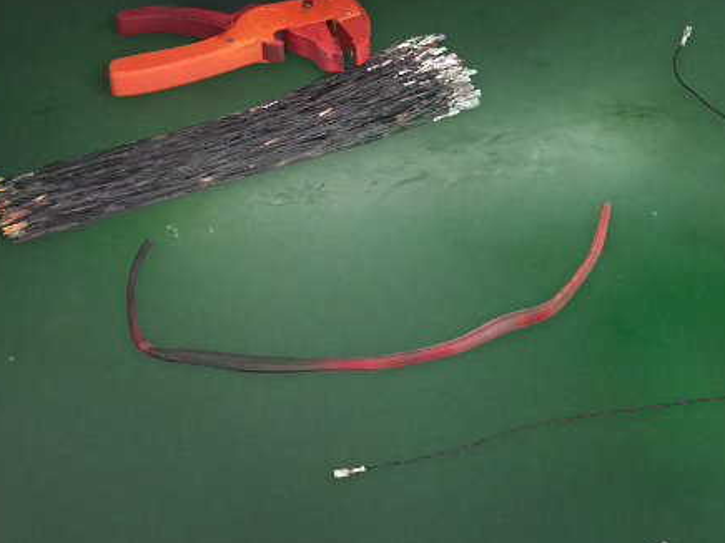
How much distance separates the camera from the spot at pixel <335, 34>? (Unit: m)
Answer: The spot at pixel <335, 34> sits about 2.15 meters away.
I'd like the distance from the camera to the spot at pixel <255, 24>. (Unit: m)
Answer: 2.13 meters or so.
Give an estimate of the distance between the spot at pixel <25, 195> and the spot at pixel <93, 188>. (Unit: m)
Answer: Roughly 0.04 meters in a straight line.
Depth of the spot at pixel <93, 188> from the viewer? (Unit: m)
Answer: 2.03 meters or so.
At what distance from the camera does the spot at pixel <25, 195> appear? (Unit: m)
Answer: I'd say 2.03 meters.
please estimate depth for the spot at pixel <461, 63>
(Unit: m)
Answer: The spot at pixel <461, 63> sits about 2.11 meters away.
Kindly provide the distance between the spot at pixel <461, 63> and the spot at pixel <335, 34>. (Unit: m)
Answer: Best guess: 0.09 meters.
